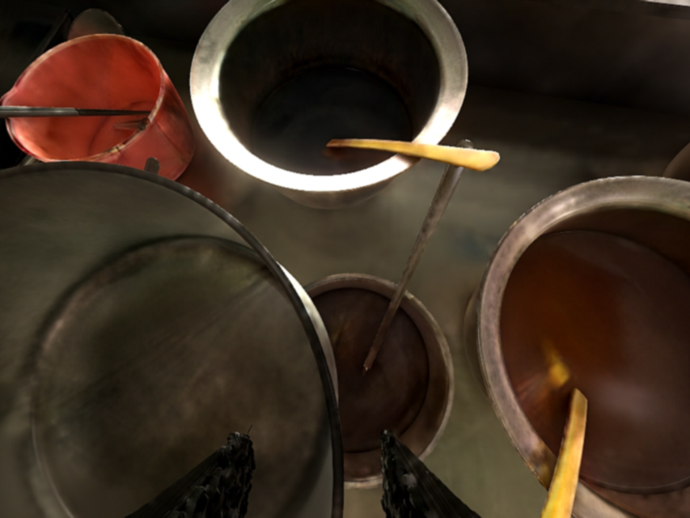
From the viewpoint of this photo, the ladle near [430, 225] is 25.8 cm away.
The distance between the camera and the chopstick near [75, 113] comes out to 33.5 cm.
Seen from the camera, the spot at pixel [336, 350] lies at a depth of 30.6 cm.
Measured from the camera, the spot at pixel [450, 375] is 24.7 cm away.
Relative to the spot at pixel [391, 19], the spot at pixel [170, 22] is further back by 12.3 cm.
The distance between the lens and the spot at pixel [5, 176] is 8.8 cm.
The image puts the spot at pixel [384, 41] at a depth of 33.4 cm.
Relative to the camera, the spot at pixel [485, 282] sits at a depth of 21.6 cm.
